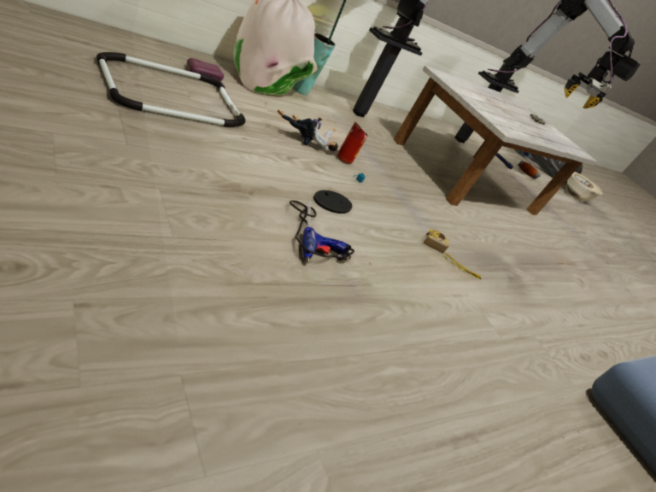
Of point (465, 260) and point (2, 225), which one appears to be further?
point (465, 260)

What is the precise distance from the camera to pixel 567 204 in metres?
2.262

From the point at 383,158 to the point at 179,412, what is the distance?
1.222 m

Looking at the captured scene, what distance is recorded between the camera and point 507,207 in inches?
73.48

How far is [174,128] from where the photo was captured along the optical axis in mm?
1209

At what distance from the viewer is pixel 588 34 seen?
2.382m

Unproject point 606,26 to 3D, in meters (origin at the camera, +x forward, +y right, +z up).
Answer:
(1.758, 1.034, 0.812)

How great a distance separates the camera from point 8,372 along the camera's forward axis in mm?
596

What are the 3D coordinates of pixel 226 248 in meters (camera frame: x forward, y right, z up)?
(0.952, -0.203, -0.006)

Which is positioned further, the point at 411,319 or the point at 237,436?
the point at 411,319

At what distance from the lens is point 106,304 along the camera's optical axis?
73.3 centimetres

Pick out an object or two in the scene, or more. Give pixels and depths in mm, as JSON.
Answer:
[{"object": "purple rounded block", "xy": [192, 65], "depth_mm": 1474}, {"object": "cream round container", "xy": [594, 192], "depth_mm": 2324}, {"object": "blue glue gun", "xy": [333, 245], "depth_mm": 1093}, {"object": "red cut can", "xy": [357, 142], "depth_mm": 1450}, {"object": "beige tape measure", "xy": [437, 240], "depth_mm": 1323}]

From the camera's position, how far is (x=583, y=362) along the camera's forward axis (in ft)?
4.043

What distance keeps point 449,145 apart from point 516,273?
87.3 centimetres

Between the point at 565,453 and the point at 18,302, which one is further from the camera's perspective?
the point at 565,453

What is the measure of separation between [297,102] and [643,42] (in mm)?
2115

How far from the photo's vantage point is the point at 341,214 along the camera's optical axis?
1253 mm

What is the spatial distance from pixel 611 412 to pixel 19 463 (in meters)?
1.131
